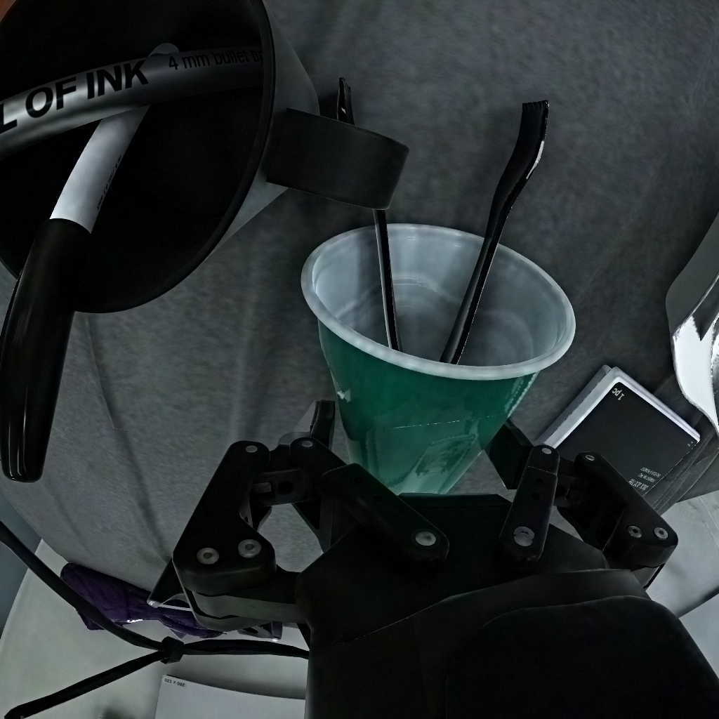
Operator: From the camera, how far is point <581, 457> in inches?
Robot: 4.6
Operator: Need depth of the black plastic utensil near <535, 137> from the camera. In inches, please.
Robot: 4.5
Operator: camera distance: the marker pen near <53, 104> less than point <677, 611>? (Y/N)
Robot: Y
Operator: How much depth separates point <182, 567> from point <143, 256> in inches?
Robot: 0.9
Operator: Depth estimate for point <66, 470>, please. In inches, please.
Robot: 10.5
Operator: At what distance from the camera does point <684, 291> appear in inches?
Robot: 5.1
